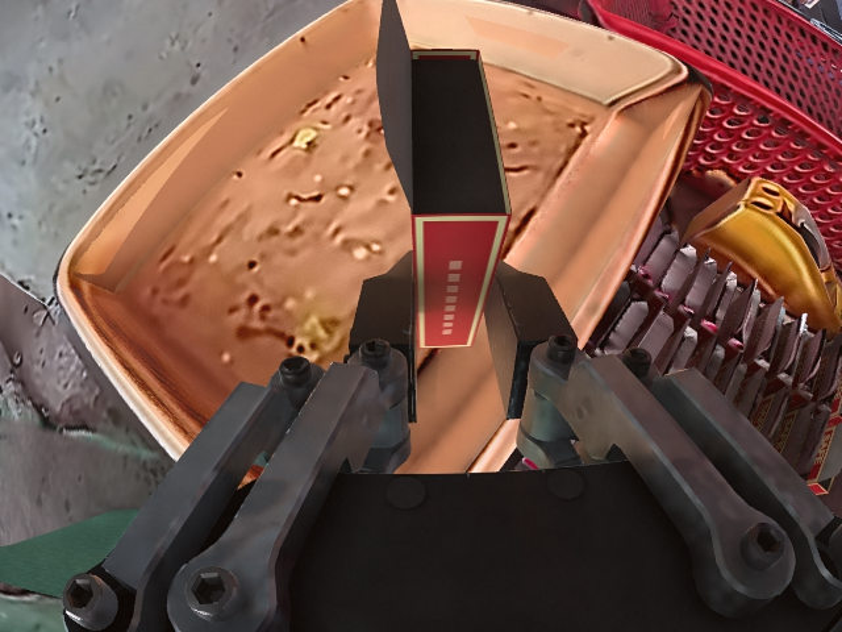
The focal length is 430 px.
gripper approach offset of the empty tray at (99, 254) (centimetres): 14.1
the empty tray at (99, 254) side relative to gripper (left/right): left
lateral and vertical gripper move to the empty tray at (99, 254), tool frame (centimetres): left: 26.9 and down: 4.9
